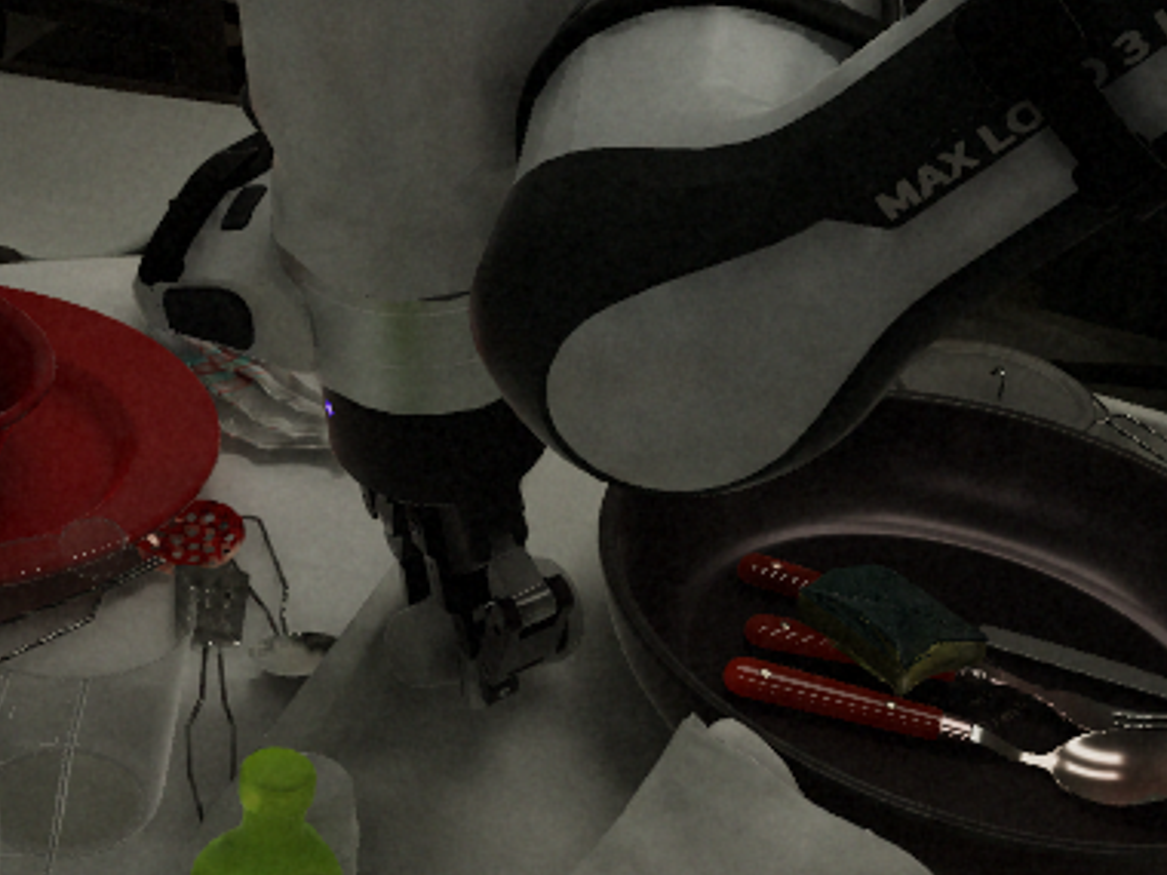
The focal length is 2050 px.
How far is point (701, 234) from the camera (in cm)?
45.2
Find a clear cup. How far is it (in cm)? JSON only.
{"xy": [62, 778], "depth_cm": 61.3}
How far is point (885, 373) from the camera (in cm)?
48.0
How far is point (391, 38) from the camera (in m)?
0.516
